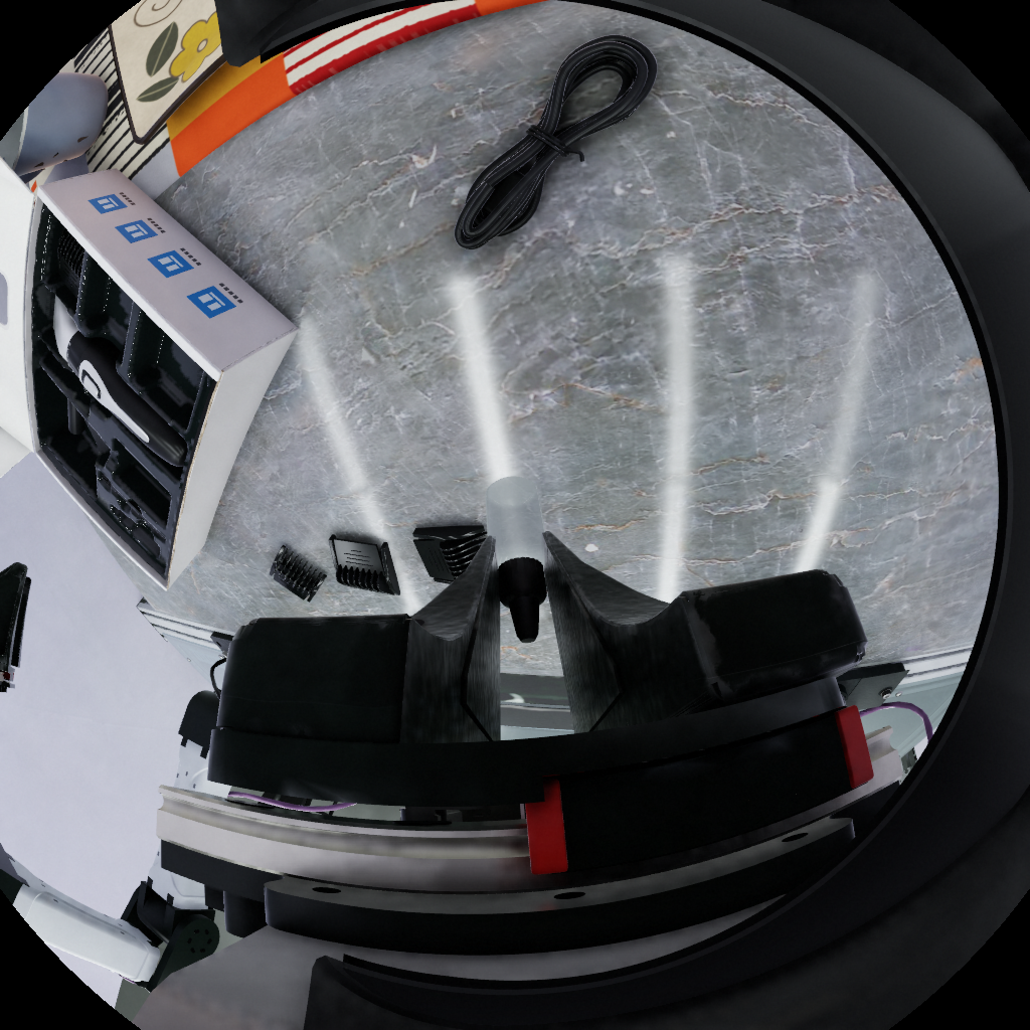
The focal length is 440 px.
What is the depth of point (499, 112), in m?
0.125
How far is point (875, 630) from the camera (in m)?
0.265
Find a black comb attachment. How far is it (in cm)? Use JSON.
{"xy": [365, 558], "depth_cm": 29.4}
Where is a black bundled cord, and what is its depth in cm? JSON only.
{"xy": [490, 191], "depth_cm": 13.5}
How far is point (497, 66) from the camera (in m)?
0.111
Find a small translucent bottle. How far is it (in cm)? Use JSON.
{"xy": [519, 505], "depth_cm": 14.8}
